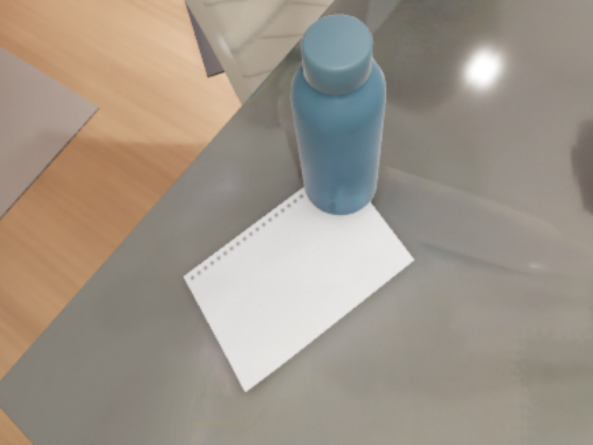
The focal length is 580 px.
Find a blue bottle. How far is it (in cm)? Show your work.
Location: (342, 139)
Edges: (296, 140), (382, 135)
Size in the image = √((382 − 296)² + (140 − 135)²) = 86 px
Real size ≈ 6.6 cm
Distance = focal length × real size ÷ size in the image = 580 × 6.6 ÷ 86 = 44.5 cm
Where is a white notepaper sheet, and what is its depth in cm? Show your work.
Location: (320, 272)
Edges: (215, 334), (377, 211)
Size in the image = √((377 − 215)² + (334 − 211)²) = 203 px
Real size ≈ 18.8 cm
Distance = focal length × real size ÷ size in the image = 580 × 18.8 ÷ 203 = 53.7 cm
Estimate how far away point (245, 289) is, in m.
0.53
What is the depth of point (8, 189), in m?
1.57
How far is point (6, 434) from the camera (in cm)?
131.0
